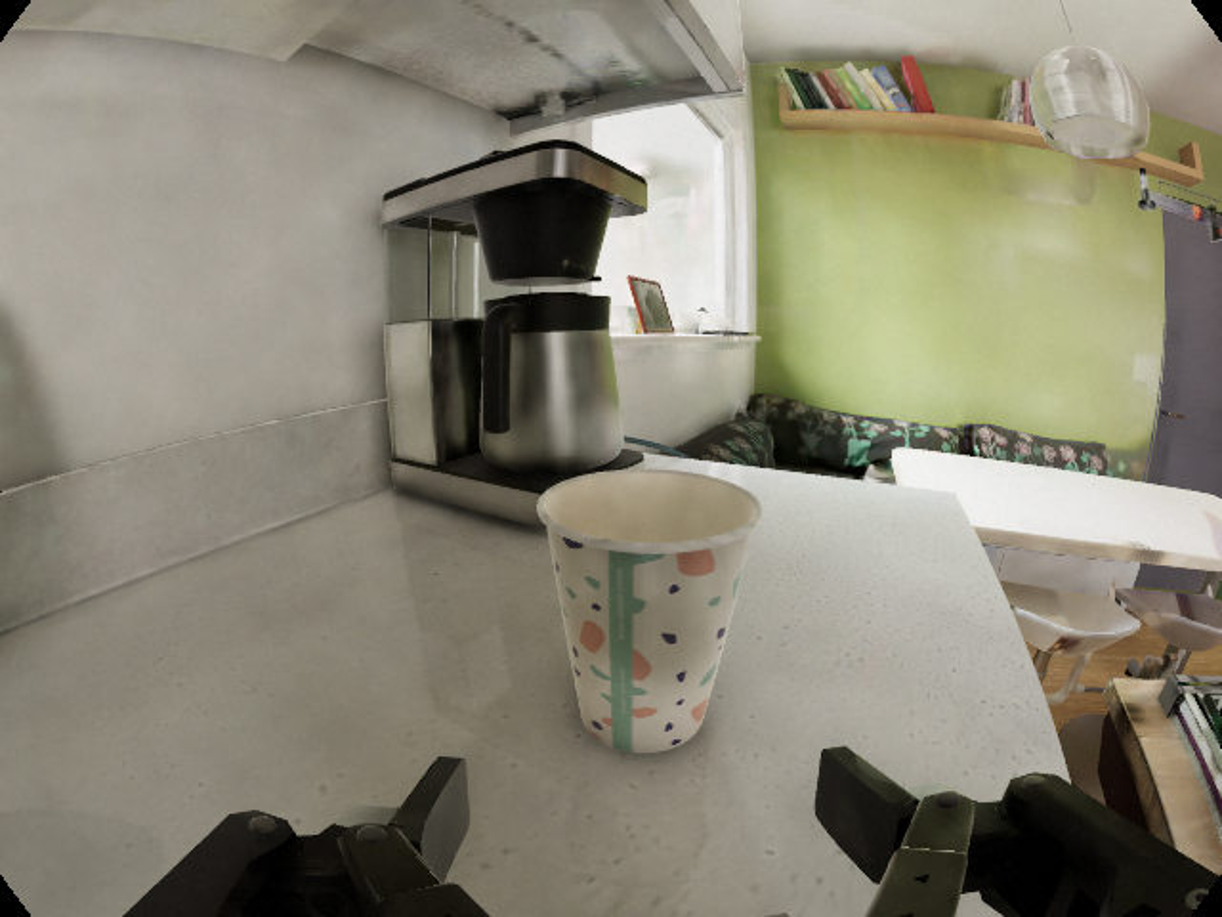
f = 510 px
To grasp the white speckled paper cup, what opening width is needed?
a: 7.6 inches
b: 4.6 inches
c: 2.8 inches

c

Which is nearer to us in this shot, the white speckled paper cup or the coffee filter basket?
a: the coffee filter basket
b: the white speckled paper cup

b

